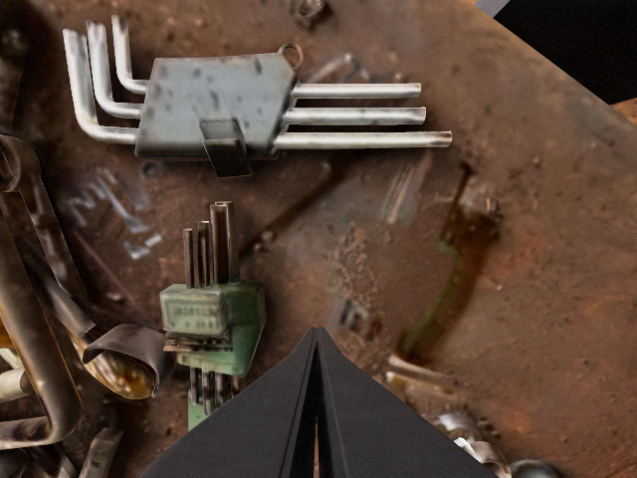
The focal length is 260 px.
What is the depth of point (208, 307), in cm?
11.8
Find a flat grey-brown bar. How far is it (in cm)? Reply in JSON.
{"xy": [102, 451], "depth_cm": 15.3}
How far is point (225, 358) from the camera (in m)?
0.131
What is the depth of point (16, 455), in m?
0.160
